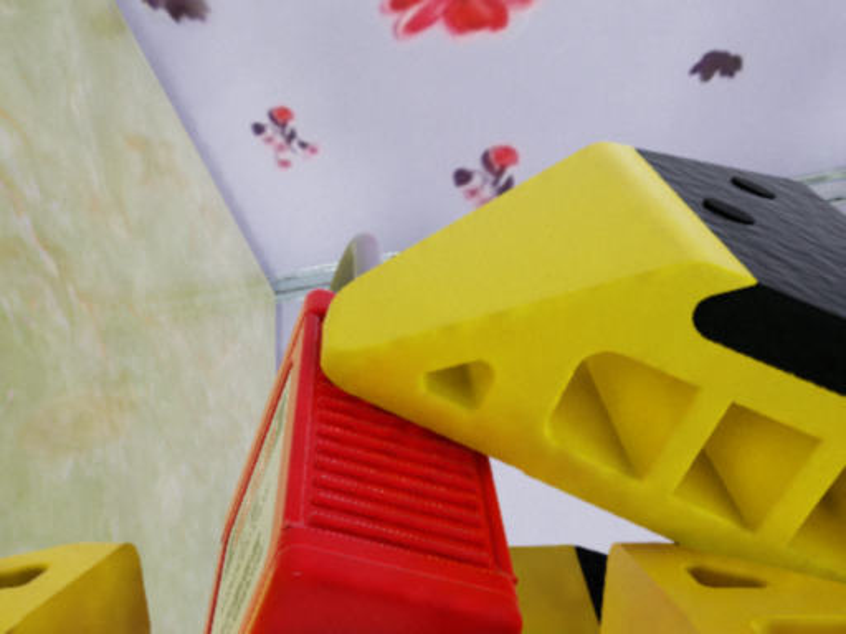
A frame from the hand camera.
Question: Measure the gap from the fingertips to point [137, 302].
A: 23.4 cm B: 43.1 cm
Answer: B

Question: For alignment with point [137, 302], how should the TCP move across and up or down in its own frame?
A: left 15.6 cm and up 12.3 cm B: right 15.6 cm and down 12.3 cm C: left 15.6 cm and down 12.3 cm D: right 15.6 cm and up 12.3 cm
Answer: C

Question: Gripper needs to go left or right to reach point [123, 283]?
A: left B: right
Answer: A

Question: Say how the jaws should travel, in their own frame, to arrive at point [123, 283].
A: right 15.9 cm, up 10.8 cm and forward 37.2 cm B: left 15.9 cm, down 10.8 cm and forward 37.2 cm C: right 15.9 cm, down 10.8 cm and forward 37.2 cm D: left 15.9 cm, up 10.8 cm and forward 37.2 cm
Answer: B

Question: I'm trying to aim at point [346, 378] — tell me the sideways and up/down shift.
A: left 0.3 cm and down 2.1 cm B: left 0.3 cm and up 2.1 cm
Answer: B

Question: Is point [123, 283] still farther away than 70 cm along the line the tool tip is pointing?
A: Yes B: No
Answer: B

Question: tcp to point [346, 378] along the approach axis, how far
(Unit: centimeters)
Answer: 0.6 cm

